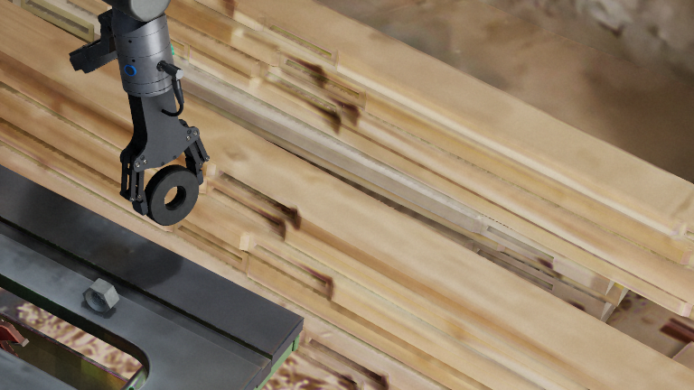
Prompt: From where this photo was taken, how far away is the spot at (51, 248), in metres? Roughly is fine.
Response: 2.2 m

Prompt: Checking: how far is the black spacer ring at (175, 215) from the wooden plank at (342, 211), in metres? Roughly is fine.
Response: 1.2 m

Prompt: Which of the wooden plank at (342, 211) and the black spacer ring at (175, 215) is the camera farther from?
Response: the wooden plank

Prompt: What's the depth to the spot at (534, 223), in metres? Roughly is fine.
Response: 3.3 m

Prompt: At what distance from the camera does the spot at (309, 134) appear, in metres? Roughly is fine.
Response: 3.5 m

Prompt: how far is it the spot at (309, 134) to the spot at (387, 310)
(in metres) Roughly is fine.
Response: 0.4 m

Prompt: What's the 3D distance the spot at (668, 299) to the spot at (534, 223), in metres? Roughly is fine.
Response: 0.3 m

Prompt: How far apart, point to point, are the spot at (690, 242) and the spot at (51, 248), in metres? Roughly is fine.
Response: 1.3 m

